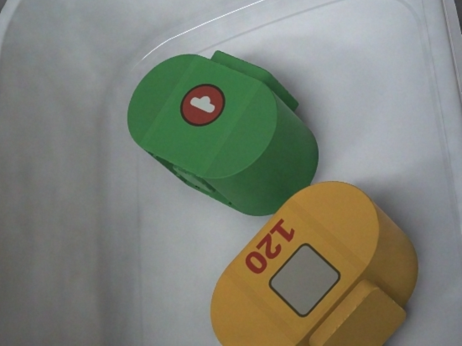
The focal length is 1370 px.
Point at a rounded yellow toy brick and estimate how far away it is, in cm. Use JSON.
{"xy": [306, 286], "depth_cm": 41.1}
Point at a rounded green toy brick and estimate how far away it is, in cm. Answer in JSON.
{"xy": [213, 140], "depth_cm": 45.4}
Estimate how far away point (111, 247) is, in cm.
49.6
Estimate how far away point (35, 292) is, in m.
0.45
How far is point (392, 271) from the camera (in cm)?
41.6
